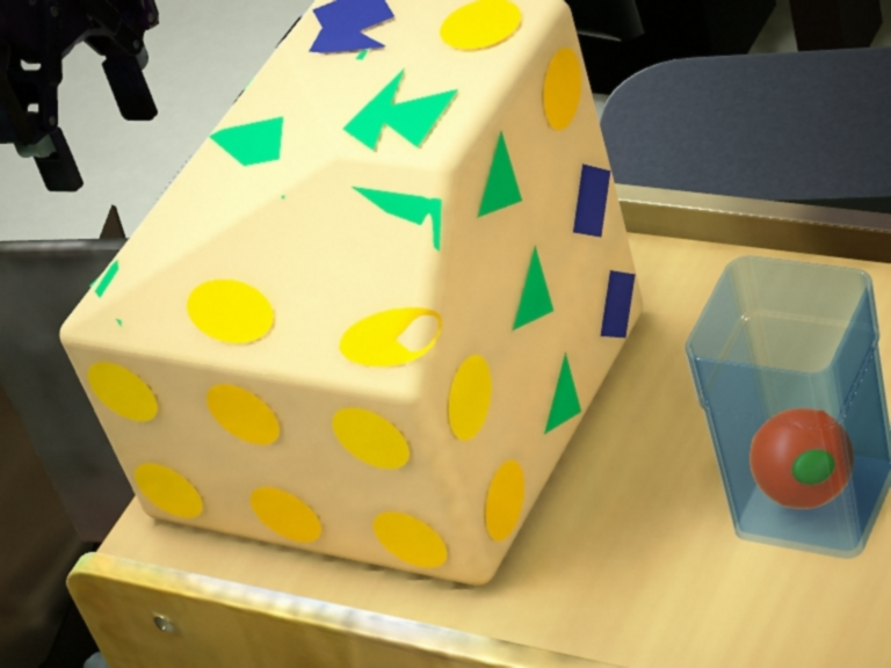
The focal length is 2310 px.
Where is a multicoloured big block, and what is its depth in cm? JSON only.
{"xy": [366, 349], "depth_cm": 89.1}
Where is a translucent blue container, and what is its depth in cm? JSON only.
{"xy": [791, 474], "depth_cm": 90.1}
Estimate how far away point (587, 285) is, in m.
1.00
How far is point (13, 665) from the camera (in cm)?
164.9
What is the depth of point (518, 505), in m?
0.96
